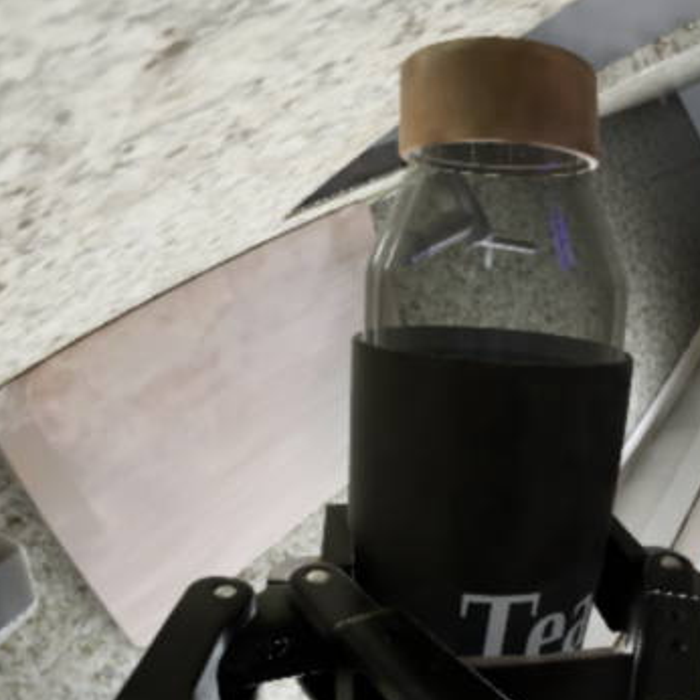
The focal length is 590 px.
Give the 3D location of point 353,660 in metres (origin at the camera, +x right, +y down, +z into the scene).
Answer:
(0.001, 0.050, 0.087)

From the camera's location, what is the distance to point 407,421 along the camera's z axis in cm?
11.5

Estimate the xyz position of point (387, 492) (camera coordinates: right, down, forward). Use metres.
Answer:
(0.008, 0.030, 0.121)

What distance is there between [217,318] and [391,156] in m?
0.247

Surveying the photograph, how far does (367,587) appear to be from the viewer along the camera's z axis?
0.129m

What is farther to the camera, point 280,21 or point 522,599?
point 280,21

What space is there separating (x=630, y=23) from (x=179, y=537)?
2.881 ft

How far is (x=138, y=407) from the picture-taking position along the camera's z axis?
1.641 ft

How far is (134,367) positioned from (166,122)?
0.352 meters

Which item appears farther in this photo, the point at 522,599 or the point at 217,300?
the point at 217,300

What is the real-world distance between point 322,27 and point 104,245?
157 mm

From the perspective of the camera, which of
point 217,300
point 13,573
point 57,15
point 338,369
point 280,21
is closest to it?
point 57,15

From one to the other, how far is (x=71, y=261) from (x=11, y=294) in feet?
0.109

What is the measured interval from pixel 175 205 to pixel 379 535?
8.39 inches

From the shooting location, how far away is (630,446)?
3.508ft

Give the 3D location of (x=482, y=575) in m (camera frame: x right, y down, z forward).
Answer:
(0.027, 0.045, 0.112)

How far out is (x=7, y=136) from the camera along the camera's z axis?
0.404 feet

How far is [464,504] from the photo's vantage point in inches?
4.37

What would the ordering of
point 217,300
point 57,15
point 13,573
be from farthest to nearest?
point 217,300, point 13,573, point 57,15

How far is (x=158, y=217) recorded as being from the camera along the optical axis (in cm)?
28.3

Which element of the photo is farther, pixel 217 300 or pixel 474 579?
pixel 217 300

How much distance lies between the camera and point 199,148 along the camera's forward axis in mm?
222

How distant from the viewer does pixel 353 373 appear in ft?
0.438
